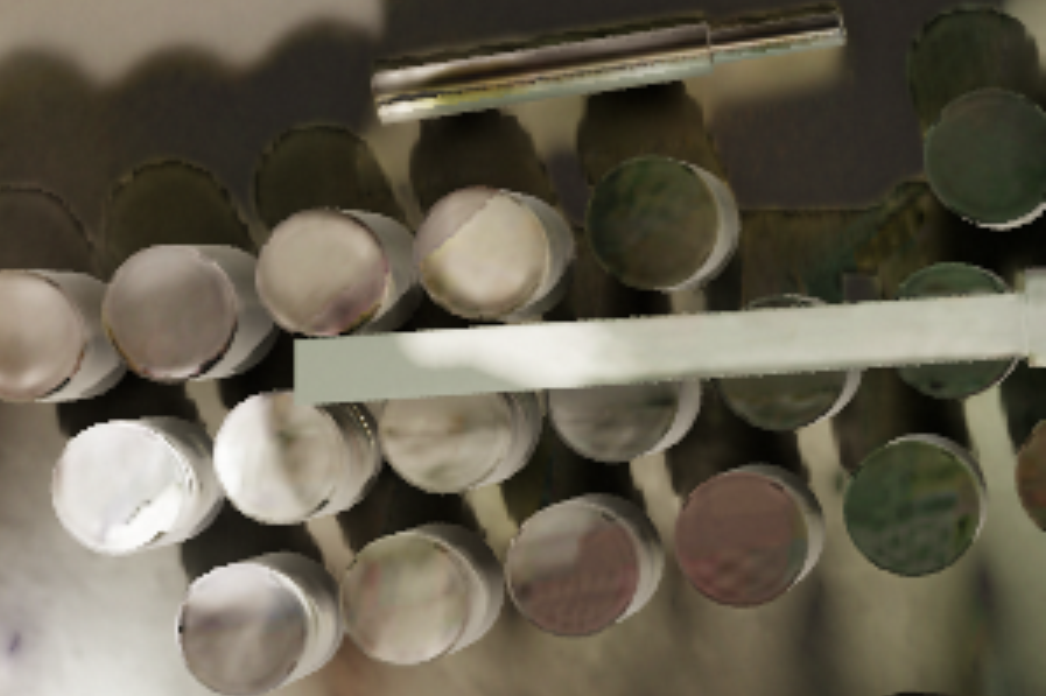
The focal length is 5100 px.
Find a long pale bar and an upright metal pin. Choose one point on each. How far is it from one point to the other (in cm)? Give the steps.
Long pale bar: pixel (953, 320), depth ≈ 152.2 cm
Upright metal pin: pixel (323, 466), depth ≈ 156.1 cm
Offset in the image plane ≈ 19.2 cm
Depth offset = 156.1 - 152.2 = 3.9 cm
Straight-line distance = √(offset in the image plane² + depth offset²) = √(19.2² + 3.9²) = 19.6 cm
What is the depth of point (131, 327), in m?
1.574
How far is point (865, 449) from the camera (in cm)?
161.5
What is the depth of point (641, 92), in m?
1.633
